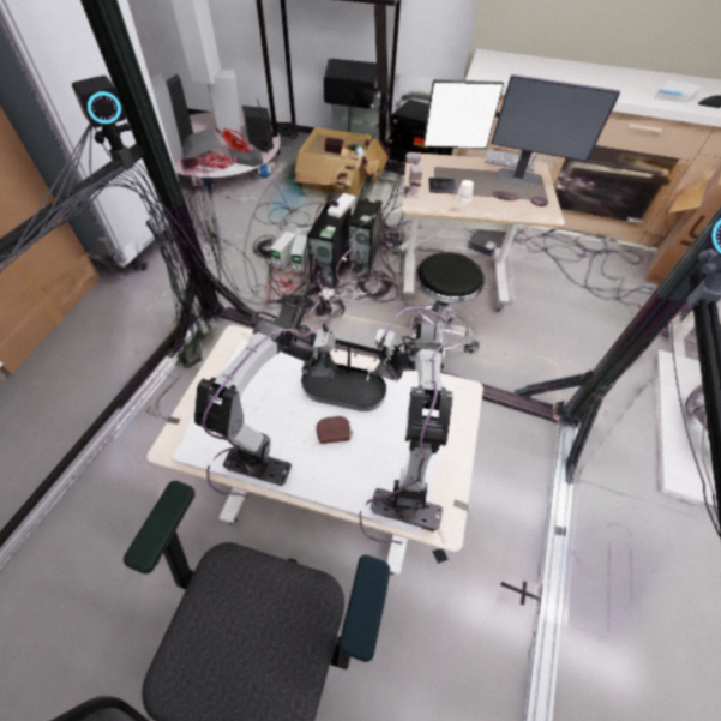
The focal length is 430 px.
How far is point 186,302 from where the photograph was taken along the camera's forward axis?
2.350 m

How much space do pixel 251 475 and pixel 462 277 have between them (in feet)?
4.346

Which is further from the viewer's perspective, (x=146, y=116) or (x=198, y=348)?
(x=198, y=348)

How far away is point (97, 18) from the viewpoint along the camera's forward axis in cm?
143.9

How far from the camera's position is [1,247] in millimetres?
1365

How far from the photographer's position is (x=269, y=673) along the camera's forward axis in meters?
1.163

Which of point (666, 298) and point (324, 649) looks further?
point (666, 298)

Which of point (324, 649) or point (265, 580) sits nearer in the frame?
point (324, 649)

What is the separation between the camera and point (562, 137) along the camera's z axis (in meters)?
2.124

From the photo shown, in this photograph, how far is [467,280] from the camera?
202.9cm

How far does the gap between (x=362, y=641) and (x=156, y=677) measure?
1.974 feet

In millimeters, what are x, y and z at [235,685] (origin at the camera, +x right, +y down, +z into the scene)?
(-335, 872, 1144)

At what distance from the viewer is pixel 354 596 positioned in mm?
1072

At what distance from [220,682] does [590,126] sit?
2.601 metres

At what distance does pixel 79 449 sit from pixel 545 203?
2.531m

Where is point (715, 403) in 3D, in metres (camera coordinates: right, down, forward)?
(0.866, 0.106, 1.071)

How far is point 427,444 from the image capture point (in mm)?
985
